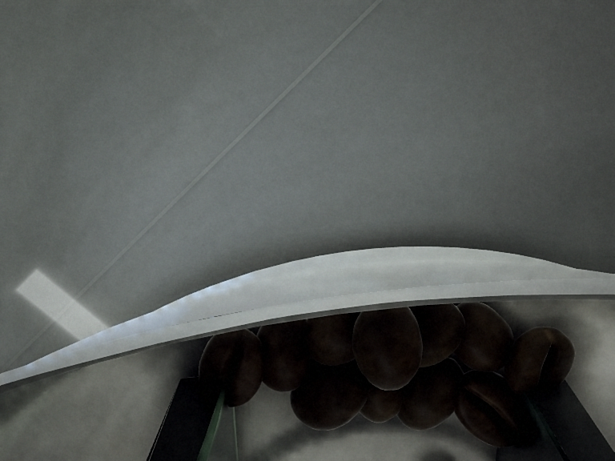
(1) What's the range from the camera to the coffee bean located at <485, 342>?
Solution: Roughly 6.6 centimeters.
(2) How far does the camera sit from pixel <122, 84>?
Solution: Roughly 6.3 centimeters.
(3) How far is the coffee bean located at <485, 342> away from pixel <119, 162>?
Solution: Roughly 4.8 centimeters.
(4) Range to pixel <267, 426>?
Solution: Roughly 7.9 centimeters.
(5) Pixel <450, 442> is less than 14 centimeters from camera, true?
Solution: Yep.
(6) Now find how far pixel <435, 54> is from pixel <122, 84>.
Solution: Roughly 3.5 centimeters.
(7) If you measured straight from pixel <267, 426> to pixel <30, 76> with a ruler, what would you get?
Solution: Roughly 5.4 centimeters.
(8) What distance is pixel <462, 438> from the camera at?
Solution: Roughly 7.8 centimeters.
